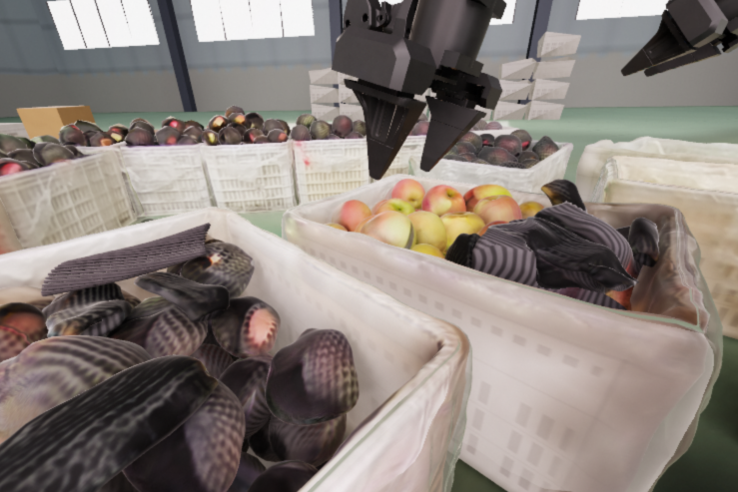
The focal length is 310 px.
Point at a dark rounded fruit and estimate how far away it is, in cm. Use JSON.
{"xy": [308, 390], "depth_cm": 26.5}
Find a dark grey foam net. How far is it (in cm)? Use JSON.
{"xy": [188, 249], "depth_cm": 38.8}
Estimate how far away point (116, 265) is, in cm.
35.5
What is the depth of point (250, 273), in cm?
42.9
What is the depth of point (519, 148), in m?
1.040
